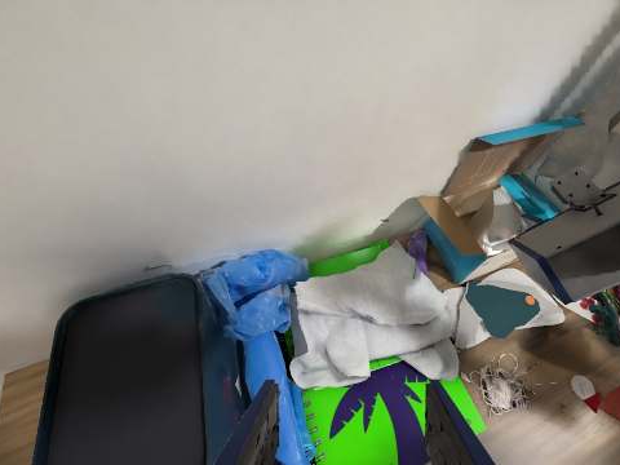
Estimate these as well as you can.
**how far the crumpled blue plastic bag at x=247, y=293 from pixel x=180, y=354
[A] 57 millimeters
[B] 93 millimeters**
[B] 93 millimeters

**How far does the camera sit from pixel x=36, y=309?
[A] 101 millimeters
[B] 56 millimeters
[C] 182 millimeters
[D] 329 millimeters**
[D] 329 millimeters

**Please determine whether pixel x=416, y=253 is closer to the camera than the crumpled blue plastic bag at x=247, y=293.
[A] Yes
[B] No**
[B] No

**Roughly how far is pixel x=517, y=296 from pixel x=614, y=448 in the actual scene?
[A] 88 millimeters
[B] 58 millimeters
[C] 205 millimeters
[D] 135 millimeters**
[C] 205 millimeters

